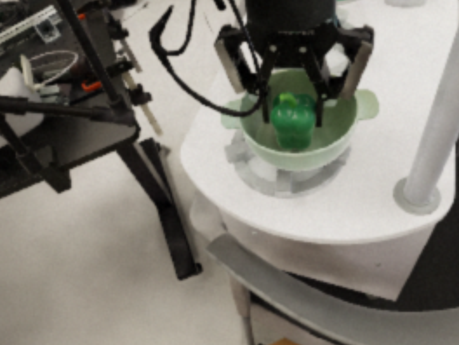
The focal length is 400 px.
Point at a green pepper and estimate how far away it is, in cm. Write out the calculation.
Pixel: (291, 121)
Endpoints: (271, 121), (314, 121)
Apparent span = 314 - 271 = 43 px
Actual span: about 4.1 cm
Depth = focal length * actual span / apparent span = 400 * 4.1 / 43 = 38.1 cm
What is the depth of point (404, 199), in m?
0.40
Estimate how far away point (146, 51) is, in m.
2.10
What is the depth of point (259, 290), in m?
0.47
